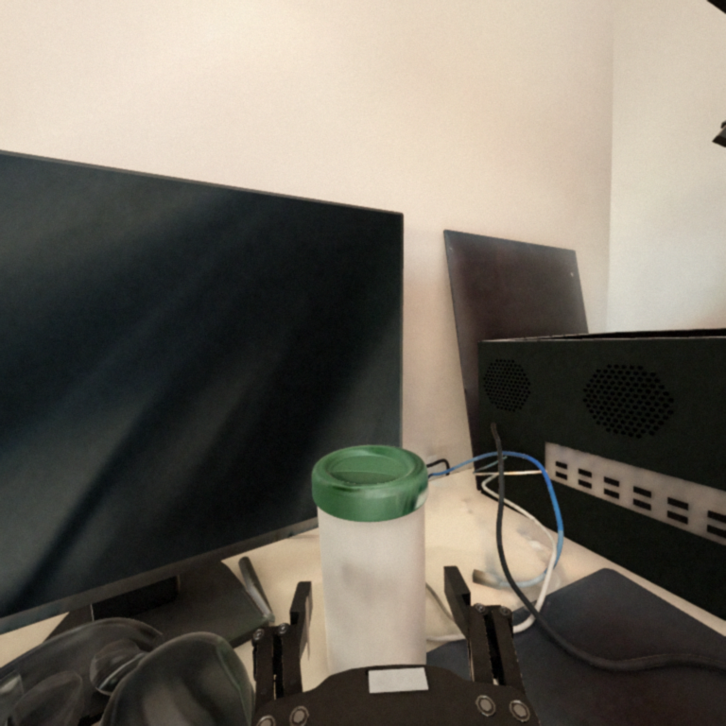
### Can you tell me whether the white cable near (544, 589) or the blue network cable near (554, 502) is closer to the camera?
The white cable.

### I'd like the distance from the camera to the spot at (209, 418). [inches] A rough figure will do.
10 inches.

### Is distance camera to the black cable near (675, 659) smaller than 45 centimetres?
Yes.

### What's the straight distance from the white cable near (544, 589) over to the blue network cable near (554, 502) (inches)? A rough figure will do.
3 inches.

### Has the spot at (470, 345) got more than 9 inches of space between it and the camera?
Yes.

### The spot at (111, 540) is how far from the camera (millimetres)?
231 millimetres.

